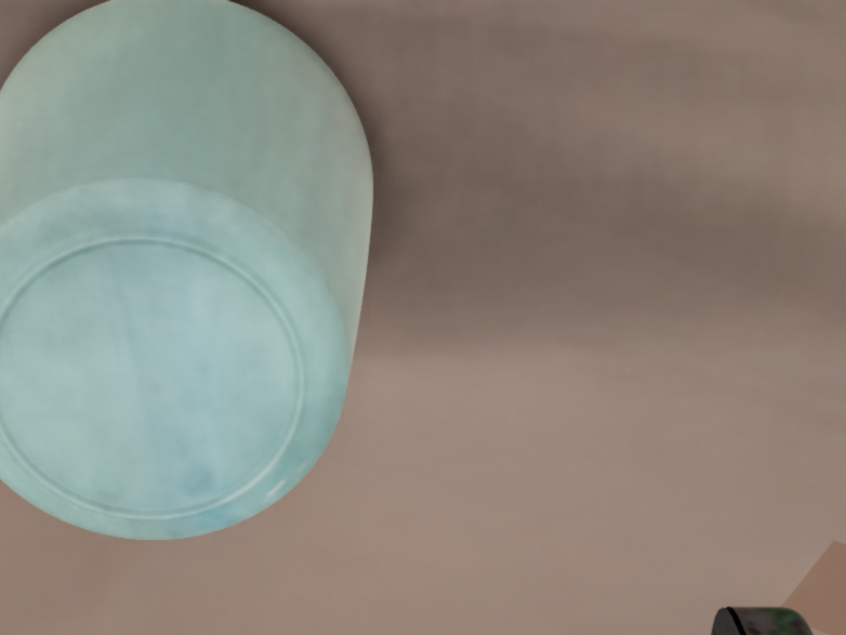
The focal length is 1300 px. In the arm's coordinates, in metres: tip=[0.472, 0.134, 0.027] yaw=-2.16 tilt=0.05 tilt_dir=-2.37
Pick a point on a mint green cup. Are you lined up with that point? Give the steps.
Mint green cup: at (237, 170)
Spot straight below the gripper: (244, 355)
Gap right in the picture ~ 0.000 m
Gap up in the picture ~ 0.023 m
Picture right, in the arm's axes = (cos(yaw), sin(yaw)) = (cos(-2.16), sin(-2.16)) = (-0.556, -0.831)
Picture up, in the arm's axes = (-sin(yaw), cos(yaw)) = (0.831, -0.556)
Move = gap right * picture right + gap up * picture up = 0.000 * (-0.556, -0.831) + 0.023 * (0.831, -0.556) = (0.019, -0.013) m
New position = tip + move = (0.472, 0.134) + (0.019, -0.013) = (0.491, 0.121) m
Distance to move = sqrt(0.019**2 + (-0.013)**2) = 0.023 m
Lined up (within 0.02 m)? 0.023 >= 0.02, so no
